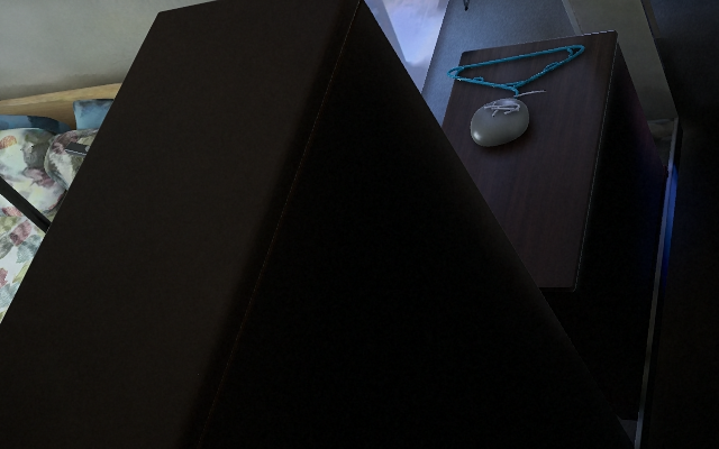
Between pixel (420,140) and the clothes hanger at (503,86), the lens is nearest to pixel (420,140).
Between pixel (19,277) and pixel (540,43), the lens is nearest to pixel (540,43).
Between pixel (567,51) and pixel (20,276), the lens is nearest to pixel (567,51).
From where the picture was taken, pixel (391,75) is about 1.55 m away.
